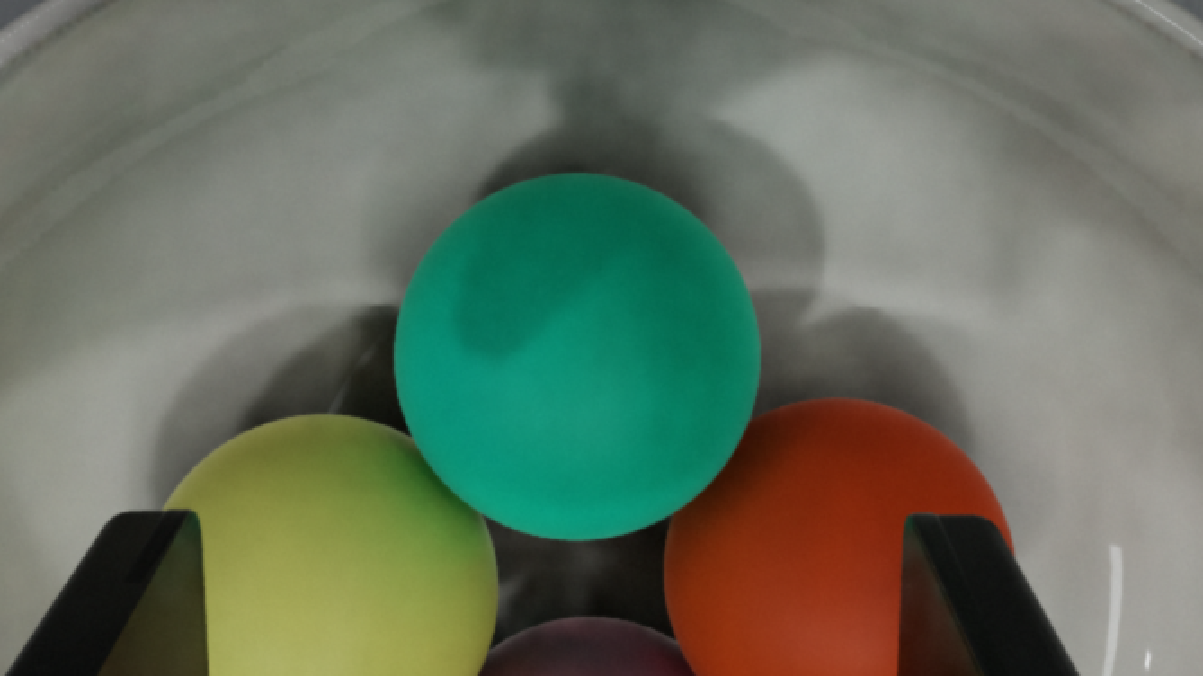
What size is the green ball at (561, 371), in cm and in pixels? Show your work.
True span ≈ 3.8 cm
Opposite edges: (447, 486), (706, 227)
Span in pixels = sqrt((706 - 447)^2 + (486 - 227)^2) = 366 px
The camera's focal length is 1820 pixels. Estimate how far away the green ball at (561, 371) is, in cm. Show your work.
Depth = focal length * true span / span in pixels = 1820 * 3.8 / 366 = 18.9 cm
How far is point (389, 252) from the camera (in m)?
0.21
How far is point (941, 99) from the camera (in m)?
0.20
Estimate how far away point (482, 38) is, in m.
0.20
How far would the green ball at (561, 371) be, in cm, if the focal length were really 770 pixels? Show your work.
Depth = focal length * true span / span in pixels = 770 * 3.8 / 366 = 8.0 cm
